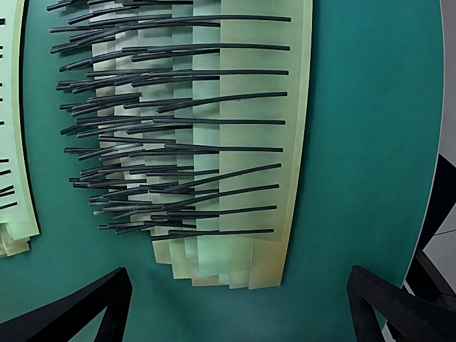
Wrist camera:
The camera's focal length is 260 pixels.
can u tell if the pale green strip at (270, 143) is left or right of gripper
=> right
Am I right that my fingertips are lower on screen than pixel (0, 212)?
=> yes
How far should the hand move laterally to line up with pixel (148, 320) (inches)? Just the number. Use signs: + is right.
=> -2.2
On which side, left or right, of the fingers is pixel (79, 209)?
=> left
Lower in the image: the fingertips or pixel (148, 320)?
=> pixel (148, 320)
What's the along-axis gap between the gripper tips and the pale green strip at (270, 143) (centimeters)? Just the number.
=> 0.7
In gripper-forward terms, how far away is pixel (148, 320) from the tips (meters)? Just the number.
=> 0.016
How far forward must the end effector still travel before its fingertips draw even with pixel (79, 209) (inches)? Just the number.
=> 0.6
